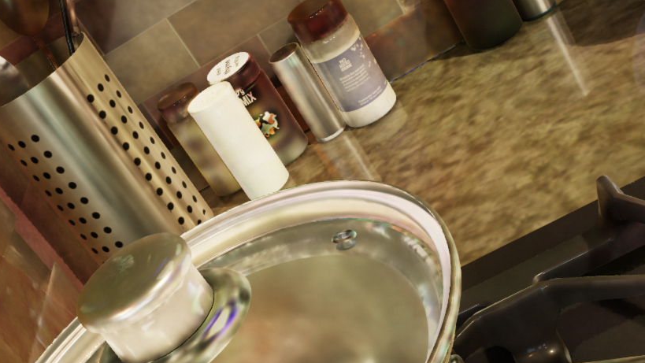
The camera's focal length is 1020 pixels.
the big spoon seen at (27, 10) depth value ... 77.3 centimeters
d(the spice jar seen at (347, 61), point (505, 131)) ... 14.7 centimeters
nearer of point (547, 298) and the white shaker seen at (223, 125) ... Point (547, 298)
